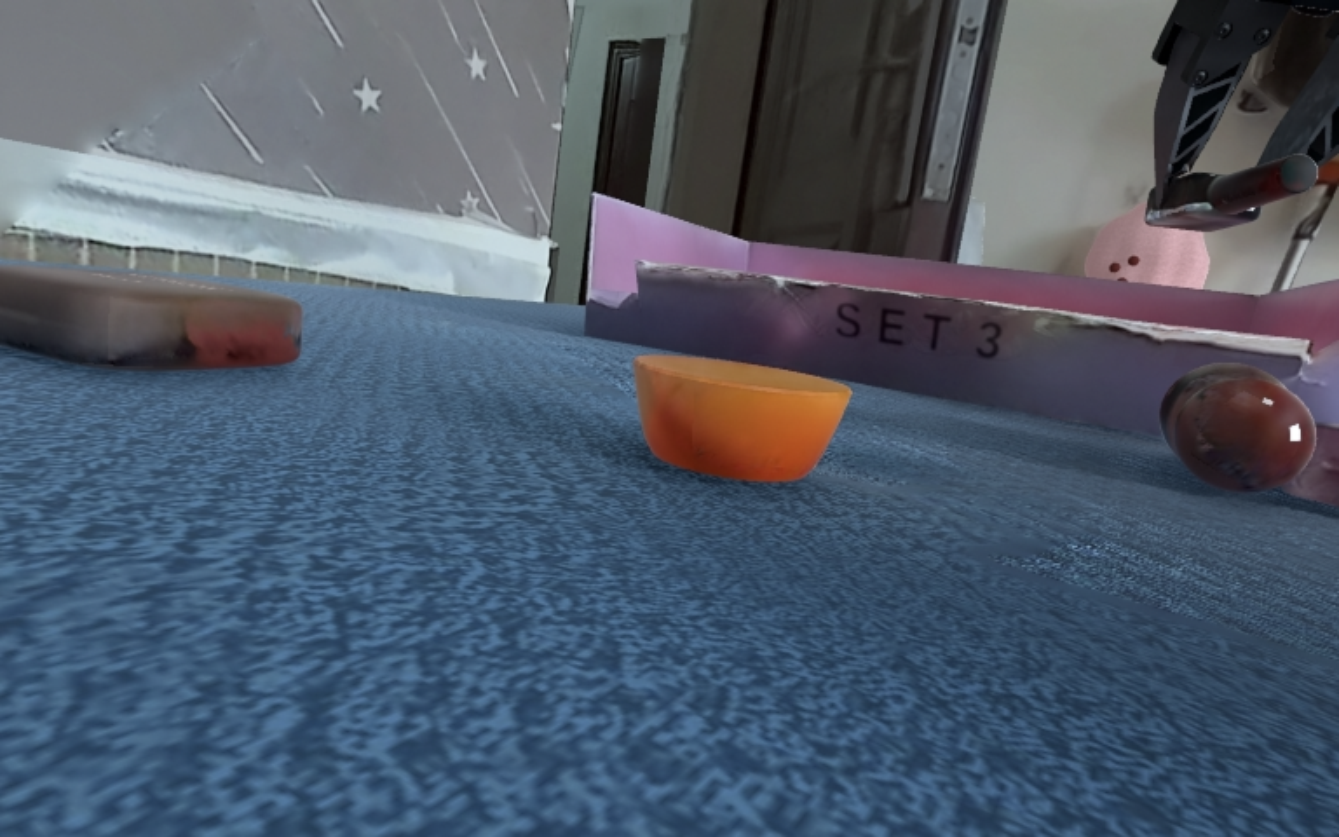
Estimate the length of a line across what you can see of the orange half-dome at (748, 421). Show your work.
Physical span ≈ 3.4 cm
Opposite edges: (638, 406), (833, 434)
Apparent span = √((833 − 638)² + (434 − 406)²) = 197 px
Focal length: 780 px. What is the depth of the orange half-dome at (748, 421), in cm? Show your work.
Depth = focal length × physical span ÷ apparent span = 780 × 3.4 ÷ 197 = 13.5 cm
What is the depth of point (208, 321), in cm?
15.8
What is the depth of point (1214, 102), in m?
0.323
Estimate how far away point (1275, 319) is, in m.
0.410
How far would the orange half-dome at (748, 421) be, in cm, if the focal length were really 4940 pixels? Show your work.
Depth = focal length × physical span ÷ apparent span = 4940 × 3.4 ÷ 197 = 85.3 cm
